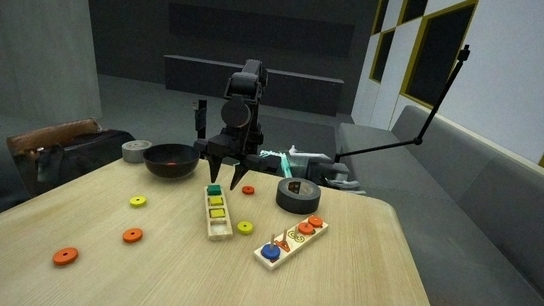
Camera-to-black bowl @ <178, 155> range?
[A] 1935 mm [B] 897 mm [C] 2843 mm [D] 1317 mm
B
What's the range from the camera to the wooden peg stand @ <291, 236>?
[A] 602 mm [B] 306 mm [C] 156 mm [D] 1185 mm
A
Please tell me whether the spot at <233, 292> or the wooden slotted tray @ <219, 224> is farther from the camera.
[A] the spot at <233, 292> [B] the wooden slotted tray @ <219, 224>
B
